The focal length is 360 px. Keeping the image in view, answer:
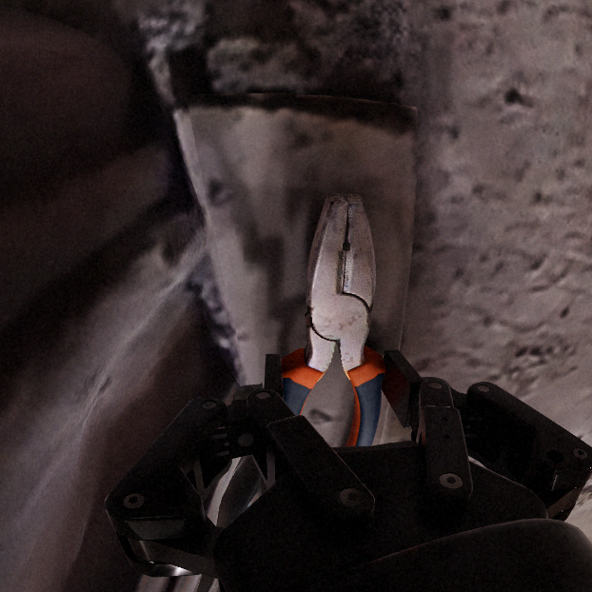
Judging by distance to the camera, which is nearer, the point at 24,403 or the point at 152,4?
the point at 24,403

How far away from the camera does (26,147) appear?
80 millimetres

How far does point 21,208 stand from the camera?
0.264 ft

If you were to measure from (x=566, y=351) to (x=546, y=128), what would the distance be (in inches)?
4.86

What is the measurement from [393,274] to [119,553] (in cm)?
17.6

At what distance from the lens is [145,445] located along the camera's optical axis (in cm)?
15.1

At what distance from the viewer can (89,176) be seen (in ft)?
0.358

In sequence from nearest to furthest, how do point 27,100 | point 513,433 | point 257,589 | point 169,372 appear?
point 257,589 → point 27,100 → point 513,433 → point 169,372

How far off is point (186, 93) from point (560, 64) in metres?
0.161

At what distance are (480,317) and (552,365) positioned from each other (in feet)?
0.211

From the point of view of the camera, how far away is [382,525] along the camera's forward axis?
66mm

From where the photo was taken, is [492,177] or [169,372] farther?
[169,372]

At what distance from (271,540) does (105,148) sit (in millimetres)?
141

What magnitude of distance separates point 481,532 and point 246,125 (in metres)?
0.144

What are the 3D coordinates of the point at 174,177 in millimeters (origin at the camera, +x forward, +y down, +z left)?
(148, -54, 53)

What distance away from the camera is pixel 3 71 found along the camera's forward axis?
6.6cm

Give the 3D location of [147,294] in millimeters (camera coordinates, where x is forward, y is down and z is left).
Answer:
(127, -1, 56)

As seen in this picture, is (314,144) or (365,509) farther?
(314,144)

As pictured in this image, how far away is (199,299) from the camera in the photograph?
197 millimetres

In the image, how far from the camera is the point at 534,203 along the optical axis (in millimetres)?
131

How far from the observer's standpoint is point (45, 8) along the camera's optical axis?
0.114 meters

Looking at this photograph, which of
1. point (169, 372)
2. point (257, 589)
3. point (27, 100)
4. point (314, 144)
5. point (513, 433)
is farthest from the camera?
point (169, 372)

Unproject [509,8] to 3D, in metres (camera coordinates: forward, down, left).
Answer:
(0.090, -0.112, -0.085)
